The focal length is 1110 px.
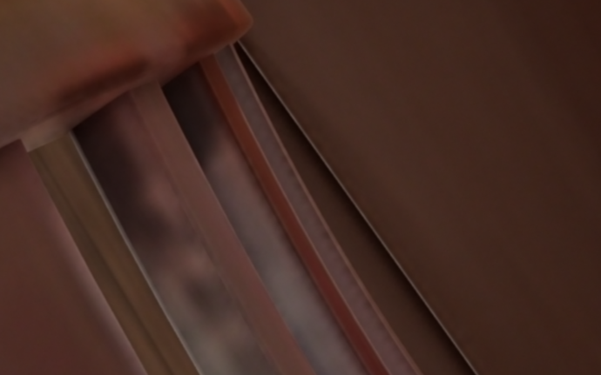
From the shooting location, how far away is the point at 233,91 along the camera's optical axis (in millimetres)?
431

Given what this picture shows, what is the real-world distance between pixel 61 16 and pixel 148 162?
0.05 metres

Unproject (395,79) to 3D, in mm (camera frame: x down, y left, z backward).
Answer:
(-58, -51, -594)

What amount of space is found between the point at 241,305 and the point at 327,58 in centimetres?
35.1

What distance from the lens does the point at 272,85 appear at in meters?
0.59

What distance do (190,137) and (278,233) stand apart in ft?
0.13

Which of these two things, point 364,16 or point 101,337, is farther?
point 364,16

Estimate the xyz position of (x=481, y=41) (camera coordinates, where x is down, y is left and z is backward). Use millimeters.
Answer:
(-79, -97, -597)

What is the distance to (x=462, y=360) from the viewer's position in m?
0.64

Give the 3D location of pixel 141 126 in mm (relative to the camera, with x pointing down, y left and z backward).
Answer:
(-13, 35, -245)

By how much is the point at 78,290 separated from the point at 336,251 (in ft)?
0.87

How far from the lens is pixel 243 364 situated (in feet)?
0.82

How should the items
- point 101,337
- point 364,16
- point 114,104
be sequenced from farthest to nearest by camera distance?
point 364,16, point 114,104, point 101,337

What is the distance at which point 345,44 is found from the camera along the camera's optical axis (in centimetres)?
59.0

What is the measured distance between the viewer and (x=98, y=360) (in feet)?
0.58

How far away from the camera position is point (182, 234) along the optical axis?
0.25 m

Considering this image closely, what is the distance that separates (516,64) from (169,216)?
15.35 inches

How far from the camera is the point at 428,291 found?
1.989 ft

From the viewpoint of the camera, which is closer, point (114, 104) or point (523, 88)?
point (114, 104)

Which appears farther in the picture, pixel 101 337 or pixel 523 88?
pixel 523 88

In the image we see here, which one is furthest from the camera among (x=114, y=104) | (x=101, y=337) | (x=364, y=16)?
(x=364, y=16)

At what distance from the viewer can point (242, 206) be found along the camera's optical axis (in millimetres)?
342

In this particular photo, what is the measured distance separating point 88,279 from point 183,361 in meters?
0.90
